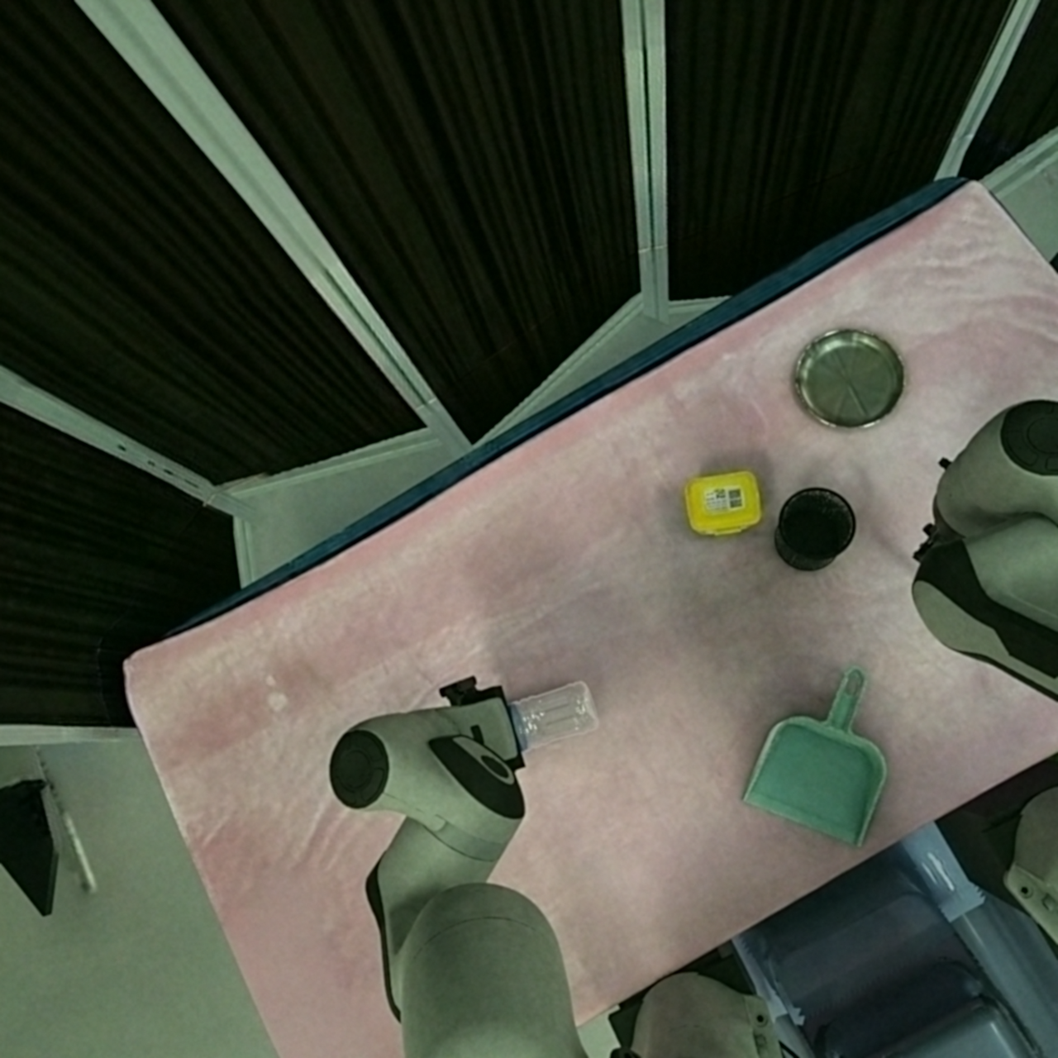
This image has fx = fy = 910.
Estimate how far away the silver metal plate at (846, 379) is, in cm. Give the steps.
Real size: about 14.0 cm
Opposite edges: (795, 378), (905, 378)
Apparent size = 905 - 795 = 110 px
Distance = focal length * real size / apparent size = 910 * 14.0 / 110 = 115.8 cm
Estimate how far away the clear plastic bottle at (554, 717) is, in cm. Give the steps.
Real size: about 6.0 cm
Opposite edges: (546, 692), (561, 738)
Apparent size = sqrt((561 - 546)^2 + (738 - 692)^2) = 48 px
Distance = focal length * real size / apparent size = 910 * 6.0 / 48 = 113.8 cm
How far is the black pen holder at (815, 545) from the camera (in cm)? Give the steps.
Real size: about 8.8 cm
Opposite edges: (786, 501), (838, 554)
Apparent size = sqrt((838 - 786)^2 + (554 - 501)^2) = 74 px
Distance = focal length * real size / apparent size = 910 * 8.8 / 74 = 108.2 cm
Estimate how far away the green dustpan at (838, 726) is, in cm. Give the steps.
Real size: about 20.5 cm
Opposite edges: (800, 823), (862, 667)
Apparent size = sqrt((862 - 800)^2 + (823 - 667)^2) = 168 px
Distance = focal length * real size / apparent size = 910 * 20.5 / 168 = 111.0 cm
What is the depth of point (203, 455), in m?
1.705
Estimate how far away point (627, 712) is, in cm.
118.2
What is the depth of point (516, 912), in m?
0.606
